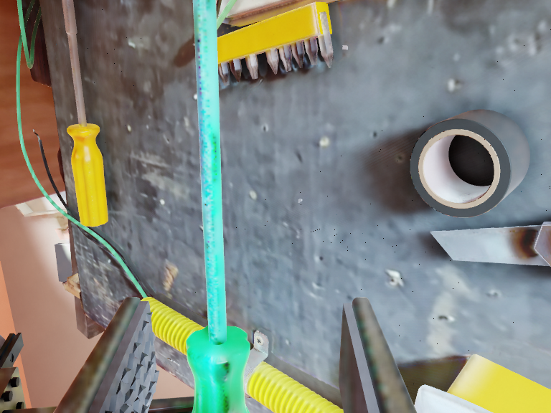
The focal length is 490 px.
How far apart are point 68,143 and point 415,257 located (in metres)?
0.33

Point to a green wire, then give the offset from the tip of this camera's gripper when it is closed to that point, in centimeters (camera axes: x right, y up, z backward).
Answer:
(20, 7), offset (-19.3, 19.1, -26.2)

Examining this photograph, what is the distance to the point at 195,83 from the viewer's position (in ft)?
1.03

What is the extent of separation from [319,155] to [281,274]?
86 millimetres

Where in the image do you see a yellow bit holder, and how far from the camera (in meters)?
(265, 39), 0.255 meters

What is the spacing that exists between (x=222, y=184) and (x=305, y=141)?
76 millimetres

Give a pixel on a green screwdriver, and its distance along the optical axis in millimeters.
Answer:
(215,345), 156 millimeters

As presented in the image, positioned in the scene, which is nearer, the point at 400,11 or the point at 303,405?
the point at 400,11

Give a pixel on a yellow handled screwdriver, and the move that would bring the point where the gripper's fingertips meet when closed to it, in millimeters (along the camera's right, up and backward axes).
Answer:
(92, 191), offset (-140, 47, -272)

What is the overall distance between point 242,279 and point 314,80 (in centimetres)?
14.8

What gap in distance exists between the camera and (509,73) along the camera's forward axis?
19.8 cm

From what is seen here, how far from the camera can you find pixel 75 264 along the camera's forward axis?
0.64 metres

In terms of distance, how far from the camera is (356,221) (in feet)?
0.87

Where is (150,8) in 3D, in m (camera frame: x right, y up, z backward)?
(-0.082, 0.129, -0.321)

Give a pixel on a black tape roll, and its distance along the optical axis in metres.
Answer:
[438, 141], 0.199 metres

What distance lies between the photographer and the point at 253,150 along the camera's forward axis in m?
0.30

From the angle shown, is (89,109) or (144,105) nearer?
(144,105)

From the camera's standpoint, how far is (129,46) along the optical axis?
13.58 inches

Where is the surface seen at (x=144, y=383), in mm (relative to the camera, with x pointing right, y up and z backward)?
(-31, -41, -115)

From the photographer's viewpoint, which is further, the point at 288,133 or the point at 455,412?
the point at 288,133

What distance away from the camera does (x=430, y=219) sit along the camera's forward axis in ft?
0.78

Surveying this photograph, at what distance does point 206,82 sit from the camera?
0.13 meters
